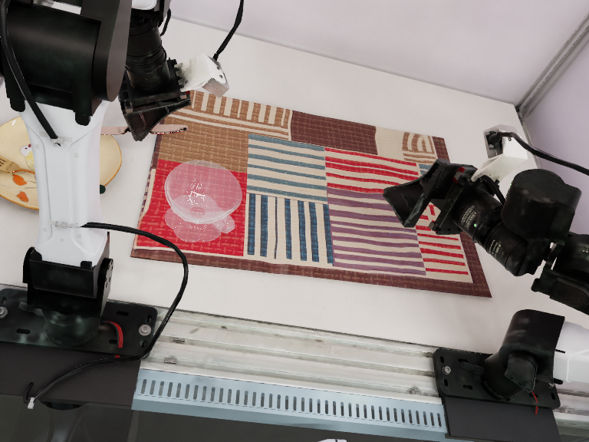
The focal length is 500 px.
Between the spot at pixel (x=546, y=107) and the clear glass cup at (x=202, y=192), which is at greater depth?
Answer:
spot at pixel (x=546, y=107)
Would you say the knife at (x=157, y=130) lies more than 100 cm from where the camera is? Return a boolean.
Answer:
False
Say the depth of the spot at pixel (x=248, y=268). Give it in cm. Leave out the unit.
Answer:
77.7
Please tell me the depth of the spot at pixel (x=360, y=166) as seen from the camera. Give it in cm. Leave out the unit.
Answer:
98.5
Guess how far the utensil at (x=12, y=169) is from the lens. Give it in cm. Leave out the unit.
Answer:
75.5
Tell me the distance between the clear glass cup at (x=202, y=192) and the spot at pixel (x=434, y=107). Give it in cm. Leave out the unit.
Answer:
64.6
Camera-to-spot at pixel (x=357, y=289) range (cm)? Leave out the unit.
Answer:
81.1
